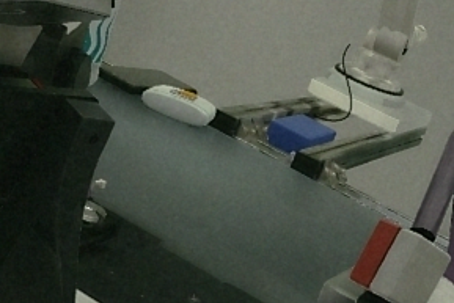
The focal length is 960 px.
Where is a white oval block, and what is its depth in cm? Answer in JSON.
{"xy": [162, 96], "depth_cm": 113.9}
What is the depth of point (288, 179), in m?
1.092
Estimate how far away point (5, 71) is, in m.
0.340
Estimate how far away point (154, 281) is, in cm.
73.3
